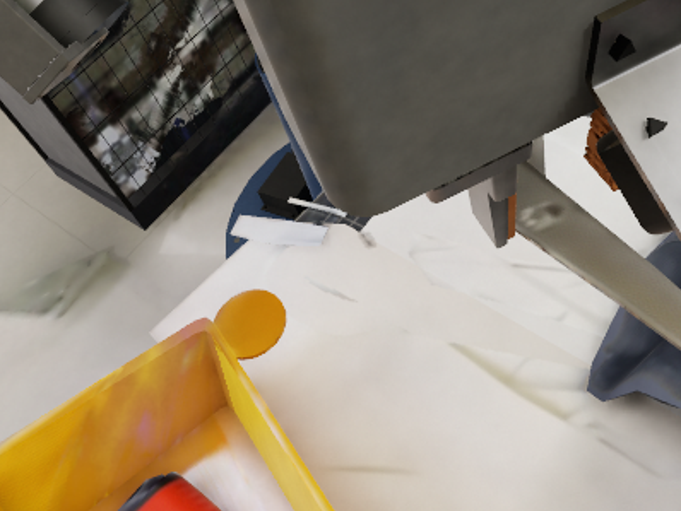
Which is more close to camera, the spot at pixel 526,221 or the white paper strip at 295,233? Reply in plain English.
The spot at pixel 526,221 is in front.
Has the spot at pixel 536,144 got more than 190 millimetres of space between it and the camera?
yes
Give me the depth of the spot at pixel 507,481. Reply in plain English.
About 341 millimetres.
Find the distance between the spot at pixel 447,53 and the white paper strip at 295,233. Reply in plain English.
Approximately 360 millimetres.
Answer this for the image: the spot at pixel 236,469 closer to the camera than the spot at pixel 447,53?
no
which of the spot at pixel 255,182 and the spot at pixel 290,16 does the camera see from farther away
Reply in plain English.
The spot at pixel 255,182, I'd say.
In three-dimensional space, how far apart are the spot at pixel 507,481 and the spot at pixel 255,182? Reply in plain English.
1031 millimetres or so.
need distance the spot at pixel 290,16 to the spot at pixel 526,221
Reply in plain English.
Somewhere around 146 millimetres.
